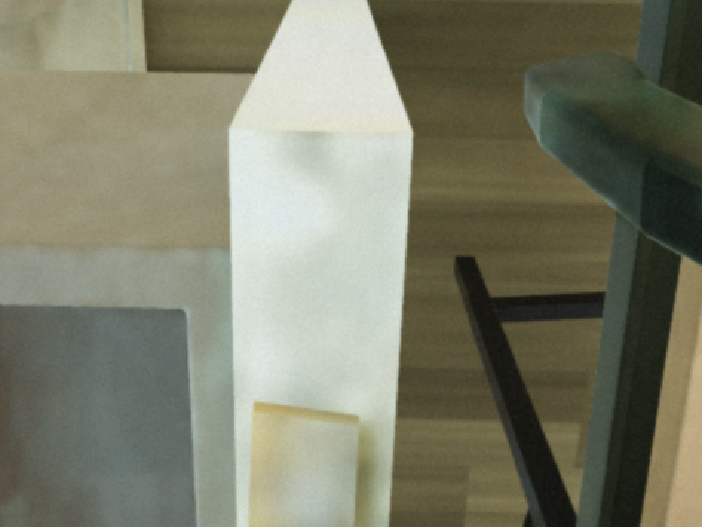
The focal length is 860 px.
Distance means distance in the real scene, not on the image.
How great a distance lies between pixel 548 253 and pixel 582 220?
0.182 ft

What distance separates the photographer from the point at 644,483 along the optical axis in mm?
250

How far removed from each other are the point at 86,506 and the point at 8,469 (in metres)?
0.030

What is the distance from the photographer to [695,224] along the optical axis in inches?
4.83

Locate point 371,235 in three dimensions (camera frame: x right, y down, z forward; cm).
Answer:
(0.2, -0.3, 8.8)

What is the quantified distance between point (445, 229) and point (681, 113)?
0.882m

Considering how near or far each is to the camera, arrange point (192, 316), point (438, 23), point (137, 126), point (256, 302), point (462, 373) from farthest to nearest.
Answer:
1. point (462, 373)
2. point (438, 23)
3. point (137, 126)
4. point (192, 316)
5. point (256, 302)

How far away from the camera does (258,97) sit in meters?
0.099

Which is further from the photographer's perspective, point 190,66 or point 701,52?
point 190,66

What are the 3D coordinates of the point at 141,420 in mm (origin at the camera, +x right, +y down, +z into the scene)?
(-71, 53, 288)

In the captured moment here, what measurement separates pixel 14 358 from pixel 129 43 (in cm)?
60.6

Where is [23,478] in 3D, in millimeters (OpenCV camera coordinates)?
(-115, 75, 297)

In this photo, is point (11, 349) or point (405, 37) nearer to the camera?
point (11, 349)

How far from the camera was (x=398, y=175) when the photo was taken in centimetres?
8.6

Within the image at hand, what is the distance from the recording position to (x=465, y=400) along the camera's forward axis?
3.691 ft

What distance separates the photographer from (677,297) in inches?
8.90

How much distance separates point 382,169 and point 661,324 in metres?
0.168

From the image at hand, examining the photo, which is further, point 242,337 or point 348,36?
point 348,36

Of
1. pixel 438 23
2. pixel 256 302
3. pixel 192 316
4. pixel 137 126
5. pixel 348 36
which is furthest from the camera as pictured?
pixel 438 23

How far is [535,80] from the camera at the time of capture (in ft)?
0.650

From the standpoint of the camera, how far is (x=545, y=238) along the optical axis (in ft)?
3.415

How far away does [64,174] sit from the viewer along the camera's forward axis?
0.157 metres

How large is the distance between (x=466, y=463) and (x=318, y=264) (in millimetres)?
1118
